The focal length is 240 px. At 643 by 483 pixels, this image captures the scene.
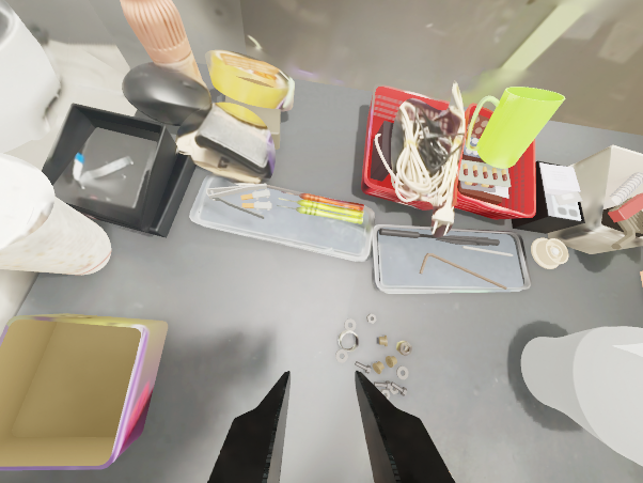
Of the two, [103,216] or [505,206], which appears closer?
[103,216]

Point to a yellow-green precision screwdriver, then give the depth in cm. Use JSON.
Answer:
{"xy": [325, 207], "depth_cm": 34.2}

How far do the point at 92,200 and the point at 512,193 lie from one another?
59.8 centimetres

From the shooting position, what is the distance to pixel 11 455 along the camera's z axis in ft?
0.649

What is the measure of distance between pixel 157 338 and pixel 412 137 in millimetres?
412

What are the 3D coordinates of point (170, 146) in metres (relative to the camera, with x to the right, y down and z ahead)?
(-0.188, -0.117, 0.287)

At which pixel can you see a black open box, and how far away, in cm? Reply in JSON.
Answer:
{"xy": [125, 174], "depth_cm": 28.7}

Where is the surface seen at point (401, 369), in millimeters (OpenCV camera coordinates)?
(103, 167, 310)

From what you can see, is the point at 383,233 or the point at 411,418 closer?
the point at 411,418

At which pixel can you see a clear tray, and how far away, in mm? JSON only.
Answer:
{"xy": [292, 228], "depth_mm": 334}

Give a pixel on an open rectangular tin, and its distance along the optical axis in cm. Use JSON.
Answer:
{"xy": [64, 420], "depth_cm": 23.4}

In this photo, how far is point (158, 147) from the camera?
26.5 cm

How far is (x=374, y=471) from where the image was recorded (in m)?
0.070

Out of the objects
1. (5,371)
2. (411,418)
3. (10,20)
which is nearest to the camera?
(411,418)

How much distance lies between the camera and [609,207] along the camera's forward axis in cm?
36.5

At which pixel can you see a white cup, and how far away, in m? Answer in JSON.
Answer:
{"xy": [84, 242], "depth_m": 0.234}

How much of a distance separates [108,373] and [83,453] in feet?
0.223

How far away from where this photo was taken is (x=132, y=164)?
291 millimetres

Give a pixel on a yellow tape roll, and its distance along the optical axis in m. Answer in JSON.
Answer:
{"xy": [229, 66], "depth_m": 0.327}

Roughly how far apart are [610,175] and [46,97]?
2.734 feet

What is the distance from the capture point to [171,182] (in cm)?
29.8

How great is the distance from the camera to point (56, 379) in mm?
241

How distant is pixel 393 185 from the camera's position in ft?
1.223
